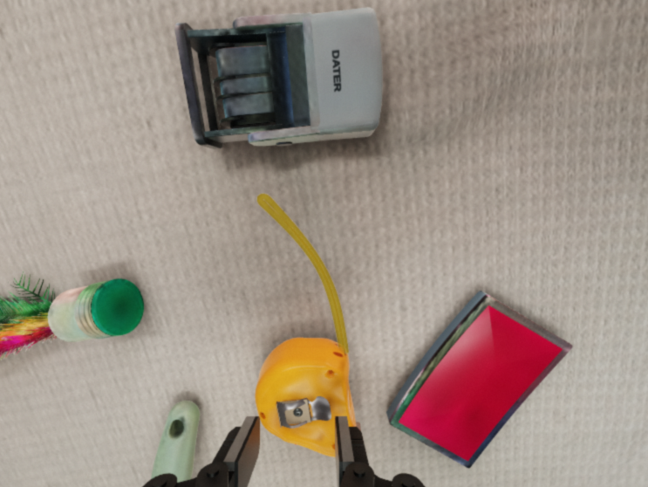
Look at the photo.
As for the spot at (314, 422) and the spot at (249, 17), the farther away is the spot at (314, 422).
By my estimate, the lint roller @ (184, 435) is 0.205 m from the camera.
The distance between the lens and the colourful tufted cylinder @ (97, 318) is 0.167 m.
From where the picture was taken, the grey roller stamp @ (323, 81) is about 0.148 m away.
The distance from the camera to the orange tape measure @ (295, 387) comes out to 0.173 m.
distance from the spot at (249, 17) to the orange tape measure @ (295, 387) is roughly 0.207 m
